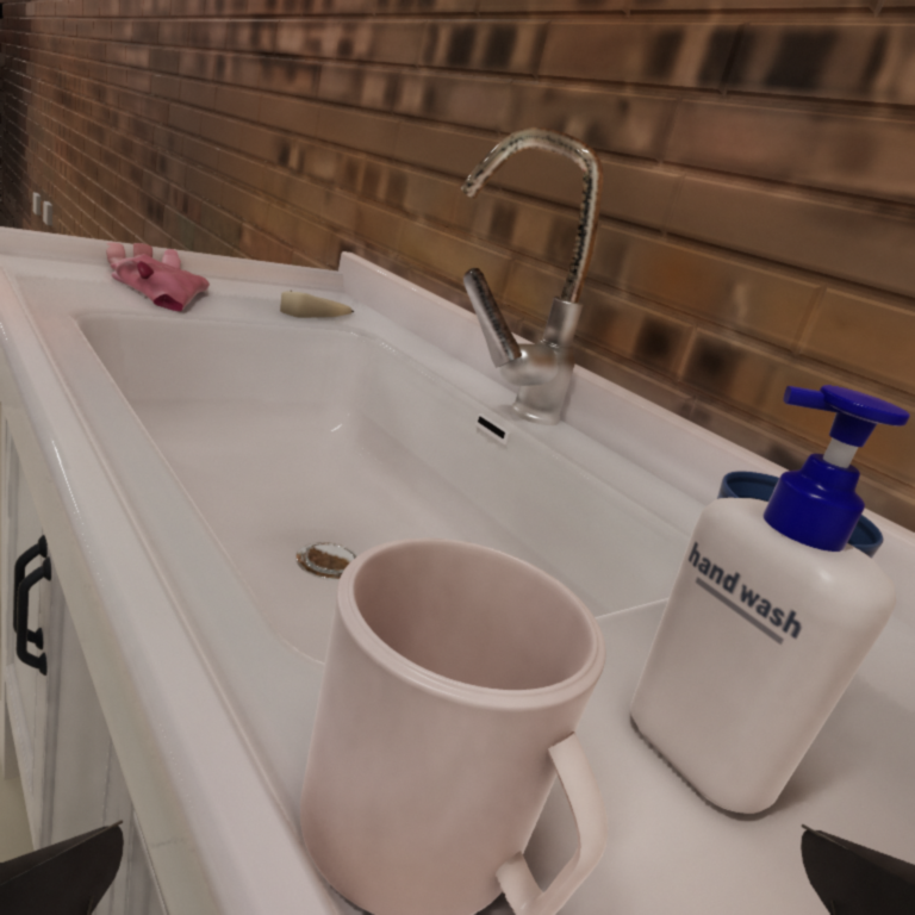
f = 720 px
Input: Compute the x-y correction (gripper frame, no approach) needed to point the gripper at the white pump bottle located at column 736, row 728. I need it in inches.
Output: right: 4.2 inches, down: 1.4 inches
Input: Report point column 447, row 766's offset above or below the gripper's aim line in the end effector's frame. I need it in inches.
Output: down: 0.7 inches
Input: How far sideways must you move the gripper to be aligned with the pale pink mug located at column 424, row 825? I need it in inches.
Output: left: 0.4 inches
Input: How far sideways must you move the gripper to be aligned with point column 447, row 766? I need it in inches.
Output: left: 0.1 inches
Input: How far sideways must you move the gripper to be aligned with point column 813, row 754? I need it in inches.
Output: right: 6.6 inches
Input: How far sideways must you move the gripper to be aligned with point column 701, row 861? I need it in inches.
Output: right: 3.5 inches
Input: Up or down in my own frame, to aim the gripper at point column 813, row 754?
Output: down
